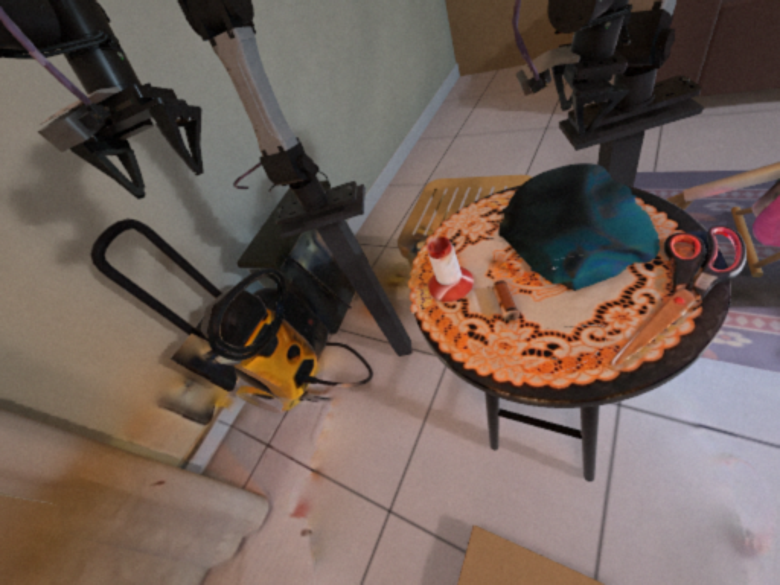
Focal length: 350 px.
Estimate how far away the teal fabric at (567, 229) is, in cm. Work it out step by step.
True span ≈ 20.0 cm
Edges: (514, 251), (635, 201)
Span in the image = √((635 − 514)² + (251 − 201)²) = 131 px
Depth = focal length × true span / span in the image = 350 × 20.0 / 131 = 53.4 cm
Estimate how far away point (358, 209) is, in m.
0.780
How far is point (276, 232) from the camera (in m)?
1.241
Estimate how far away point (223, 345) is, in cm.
89.5
